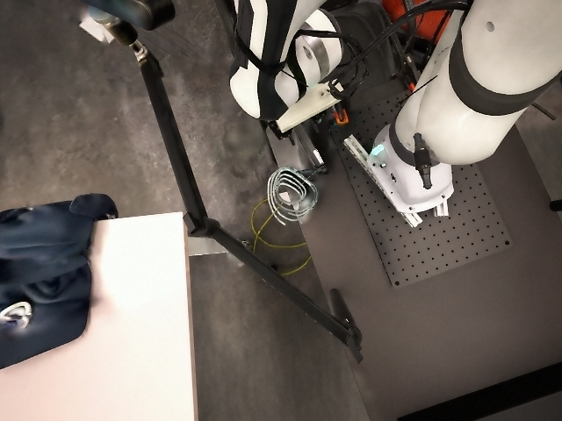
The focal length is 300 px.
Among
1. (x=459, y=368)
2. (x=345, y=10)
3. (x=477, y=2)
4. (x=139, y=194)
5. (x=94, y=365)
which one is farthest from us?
(x=139, y=194)

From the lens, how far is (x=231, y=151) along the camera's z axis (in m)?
1.597

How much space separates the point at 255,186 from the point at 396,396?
111.0 cm

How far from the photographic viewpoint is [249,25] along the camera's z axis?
1.005 ft

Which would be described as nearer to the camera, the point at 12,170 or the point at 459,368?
the point at 459,368

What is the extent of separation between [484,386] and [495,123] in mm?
663

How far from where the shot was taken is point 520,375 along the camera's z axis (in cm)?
66.1

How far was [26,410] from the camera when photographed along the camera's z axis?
0.741 metres

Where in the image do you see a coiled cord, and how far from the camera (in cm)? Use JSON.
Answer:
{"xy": [303, 196], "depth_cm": 75.5}

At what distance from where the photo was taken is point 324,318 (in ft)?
1.221

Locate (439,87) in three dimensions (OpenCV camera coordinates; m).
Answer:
(0.183, -0.142, 0.336)

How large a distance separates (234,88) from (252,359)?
1376 mm

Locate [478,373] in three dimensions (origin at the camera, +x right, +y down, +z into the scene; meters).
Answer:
(0.461, 0.381, 0.675)

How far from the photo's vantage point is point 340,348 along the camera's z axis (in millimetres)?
1426

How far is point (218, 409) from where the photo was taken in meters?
1.460

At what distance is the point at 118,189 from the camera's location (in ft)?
5.391

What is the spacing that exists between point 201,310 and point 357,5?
150.9cm
